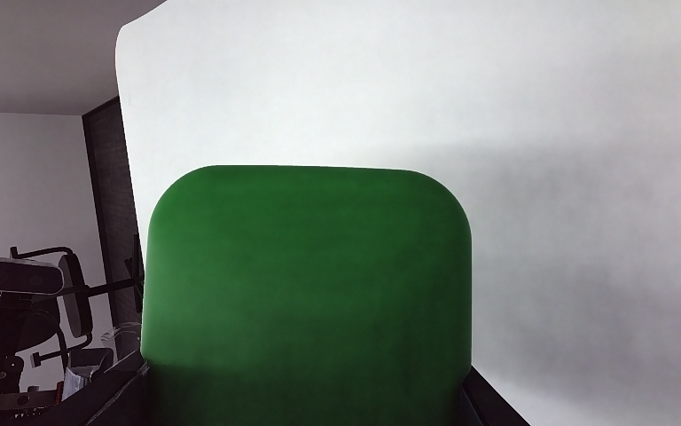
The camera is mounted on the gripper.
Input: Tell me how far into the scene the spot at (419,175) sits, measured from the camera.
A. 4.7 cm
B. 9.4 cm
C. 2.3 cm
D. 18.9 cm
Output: B
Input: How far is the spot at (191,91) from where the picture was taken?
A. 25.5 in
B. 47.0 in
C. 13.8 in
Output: C
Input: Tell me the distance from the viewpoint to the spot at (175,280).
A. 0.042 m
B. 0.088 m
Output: B
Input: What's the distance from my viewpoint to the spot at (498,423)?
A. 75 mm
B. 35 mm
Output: A
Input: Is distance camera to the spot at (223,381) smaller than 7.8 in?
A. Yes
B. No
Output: A
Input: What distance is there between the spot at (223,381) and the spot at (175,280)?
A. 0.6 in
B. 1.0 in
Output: B
